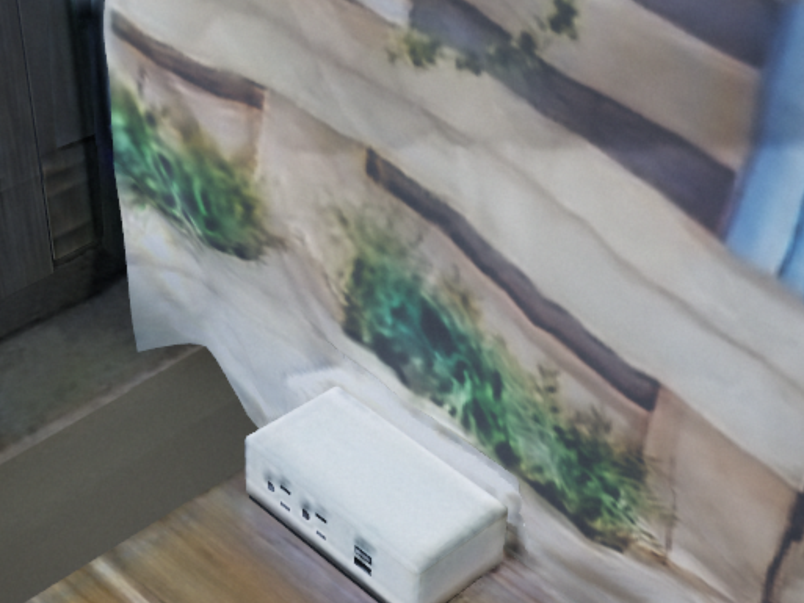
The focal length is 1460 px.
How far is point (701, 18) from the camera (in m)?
0.546
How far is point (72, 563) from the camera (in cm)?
195.3
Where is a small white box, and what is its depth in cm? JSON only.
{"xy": [430, 530], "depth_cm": 77.1}
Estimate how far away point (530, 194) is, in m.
0.675
